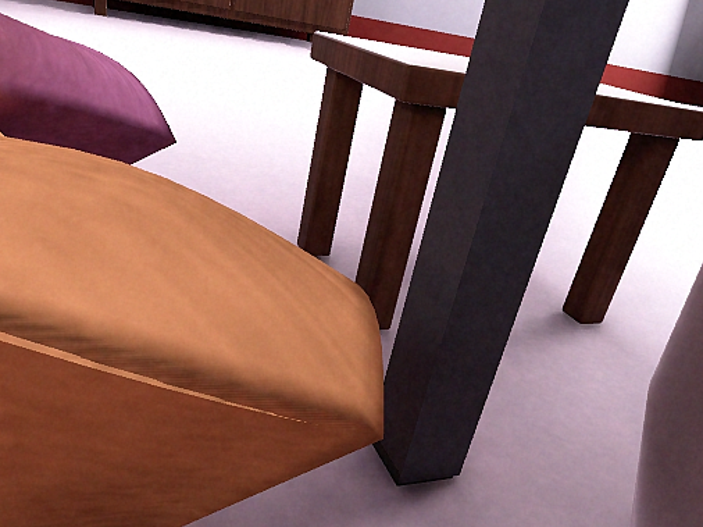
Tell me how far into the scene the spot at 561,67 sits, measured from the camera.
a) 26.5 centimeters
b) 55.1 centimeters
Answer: a)
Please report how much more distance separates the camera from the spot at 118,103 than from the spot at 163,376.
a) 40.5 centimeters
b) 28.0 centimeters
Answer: b)
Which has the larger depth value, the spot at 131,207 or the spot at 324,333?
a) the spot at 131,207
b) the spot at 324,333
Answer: b)
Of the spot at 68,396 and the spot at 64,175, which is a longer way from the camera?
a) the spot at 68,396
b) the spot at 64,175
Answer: b)
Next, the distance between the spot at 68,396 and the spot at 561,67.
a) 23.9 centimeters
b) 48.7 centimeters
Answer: a)
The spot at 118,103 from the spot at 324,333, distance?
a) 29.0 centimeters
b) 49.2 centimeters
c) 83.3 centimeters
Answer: a)
